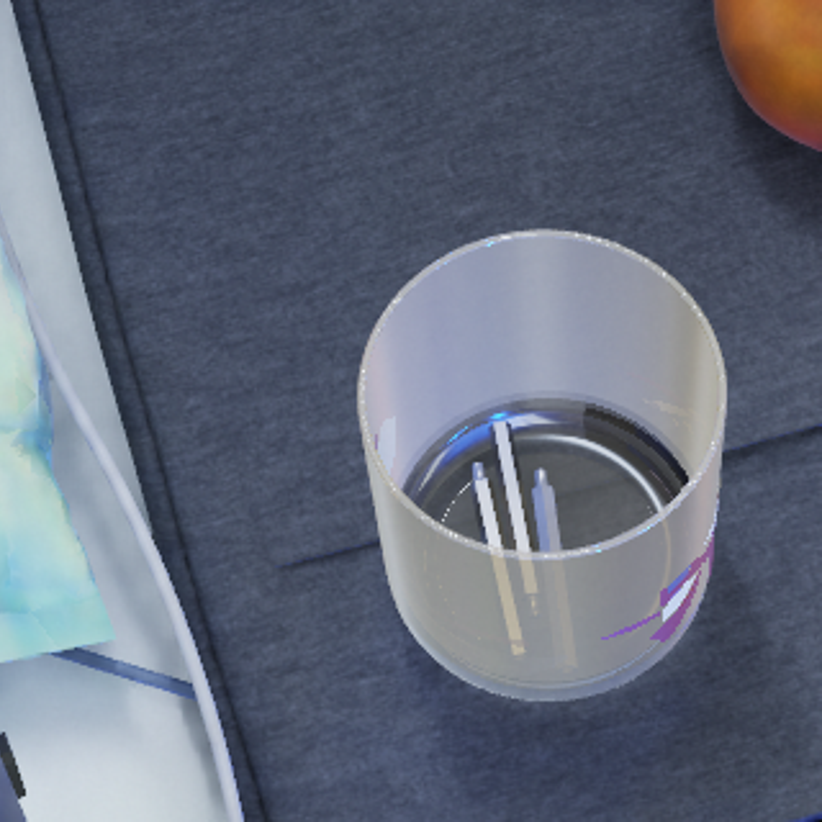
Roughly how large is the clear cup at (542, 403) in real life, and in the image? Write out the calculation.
Real size ≈ 11.0 cm
Edge pixels: (542, 229), (542, 701)
Size in pixels = 701 - 229 = 472 px
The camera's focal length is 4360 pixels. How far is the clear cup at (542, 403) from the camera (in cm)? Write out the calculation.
Depth = focal length * real size / size in pixels = 4360 * 11.0 / 472 = 101.6 cm
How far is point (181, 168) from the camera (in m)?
1.07
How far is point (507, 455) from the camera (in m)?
1.02
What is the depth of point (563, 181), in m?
1.06
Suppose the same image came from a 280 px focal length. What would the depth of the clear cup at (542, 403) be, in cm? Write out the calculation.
Depth = focal length * real size / size in pixels = 280 * 11.0 / 472 = 6.5 cm
